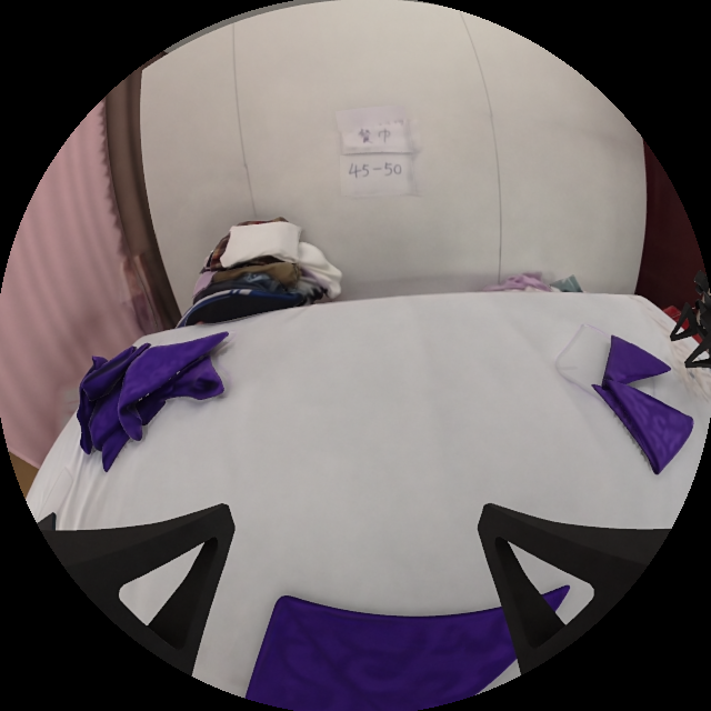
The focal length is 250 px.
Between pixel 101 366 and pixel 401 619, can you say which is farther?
pixel 101 366

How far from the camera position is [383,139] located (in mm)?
659

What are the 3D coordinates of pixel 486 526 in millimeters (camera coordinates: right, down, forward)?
(50, 65, 70)

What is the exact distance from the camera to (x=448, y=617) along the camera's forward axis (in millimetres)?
100

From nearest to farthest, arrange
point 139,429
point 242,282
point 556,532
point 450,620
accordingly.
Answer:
point 556,532 → point 450,620 → point 139,429 → point 242,282

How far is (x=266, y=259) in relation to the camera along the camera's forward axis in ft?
2.214

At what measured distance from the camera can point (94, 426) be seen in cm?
23.8

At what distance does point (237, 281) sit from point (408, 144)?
2.546 feet

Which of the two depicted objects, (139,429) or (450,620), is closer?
(450,620)

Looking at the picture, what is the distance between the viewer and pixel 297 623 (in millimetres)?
105

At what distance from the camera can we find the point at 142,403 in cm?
31.0

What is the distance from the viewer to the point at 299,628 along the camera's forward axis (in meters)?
0.102

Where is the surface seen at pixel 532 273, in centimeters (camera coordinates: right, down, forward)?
(83.5, -38.5, 91.9)

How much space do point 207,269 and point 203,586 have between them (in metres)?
0.882

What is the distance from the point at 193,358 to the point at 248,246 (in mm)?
438

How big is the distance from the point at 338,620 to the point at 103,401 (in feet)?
1.629

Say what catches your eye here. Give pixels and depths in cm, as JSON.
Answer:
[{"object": "folded purple napkin", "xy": [632, 369], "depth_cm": 22.2}]

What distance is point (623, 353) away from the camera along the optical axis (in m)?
0.247
